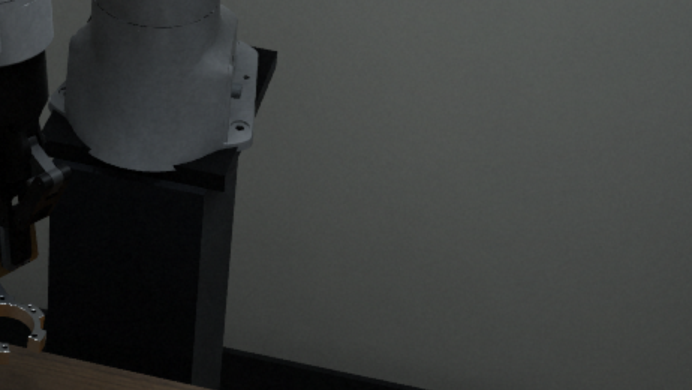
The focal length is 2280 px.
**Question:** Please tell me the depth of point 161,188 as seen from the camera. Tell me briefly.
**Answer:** Estimated at 1.99 m.

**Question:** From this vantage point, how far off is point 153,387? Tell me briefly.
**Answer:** Depth: 1.79 m.

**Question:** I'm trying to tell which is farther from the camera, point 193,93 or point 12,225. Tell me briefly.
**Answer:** Point 193,93 is farther.

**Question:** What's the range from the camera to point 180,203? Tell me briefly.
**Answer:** It's roughly 2.00 m from the lens.

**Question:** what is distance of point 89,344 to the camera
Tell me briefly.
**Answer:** That's 2.12 m.

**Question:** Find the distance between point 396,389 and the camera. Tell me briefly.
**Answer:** 2.96 m, roughly.

